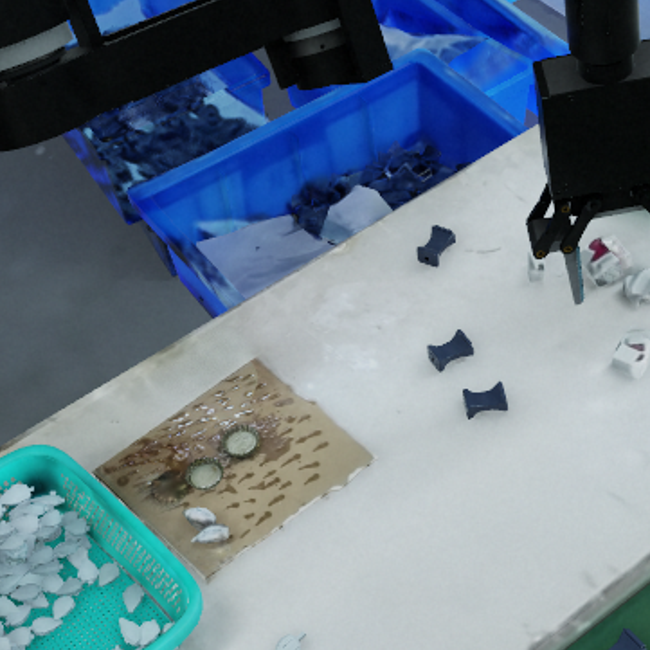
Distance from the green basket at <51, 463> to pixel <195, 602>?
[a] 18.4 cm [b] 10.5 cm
a
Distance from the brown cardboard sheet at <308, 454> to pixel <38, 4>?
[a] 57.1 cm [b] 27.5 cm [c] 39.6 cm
c
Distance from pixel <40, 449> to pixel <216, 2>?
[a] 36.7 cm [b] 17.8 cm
a
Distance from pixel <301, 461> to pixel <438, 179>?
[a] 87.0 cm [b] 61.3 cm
b
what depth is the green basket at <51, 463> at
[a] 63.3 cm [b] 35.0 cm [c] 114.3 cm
c
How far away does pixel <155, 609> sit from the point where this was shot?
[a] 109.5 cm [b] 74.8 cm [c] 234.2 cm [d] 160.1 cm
a
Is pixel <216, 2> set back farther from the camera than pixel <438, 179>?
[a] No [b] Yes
a
